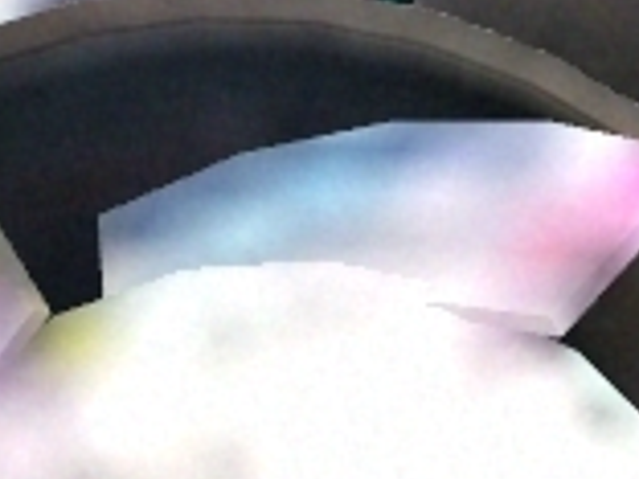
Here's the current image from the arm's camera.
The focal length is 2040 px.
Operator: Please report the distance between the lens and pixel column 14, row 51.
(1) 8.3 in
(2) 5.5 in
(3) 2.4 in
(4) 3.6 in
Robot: (4) 3.6 in
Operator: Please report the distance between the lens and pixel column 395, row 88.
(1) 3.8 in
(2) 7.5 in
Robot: (1) 3.8 in
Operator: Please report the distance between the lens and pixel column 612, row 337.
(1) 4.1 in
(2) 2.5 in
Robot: (1) 4.1 in
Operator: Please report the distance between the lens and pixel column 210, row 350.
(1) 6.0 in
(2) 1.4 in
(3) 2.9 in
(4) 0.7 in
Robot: (3) 2.9 in
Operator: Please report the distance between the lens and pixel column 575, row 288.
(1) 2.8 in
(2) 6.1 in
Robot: (1) 2.8 in
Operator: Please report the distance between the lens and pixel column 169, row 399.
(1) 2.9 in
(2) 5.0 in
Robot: (1) 2.9 in
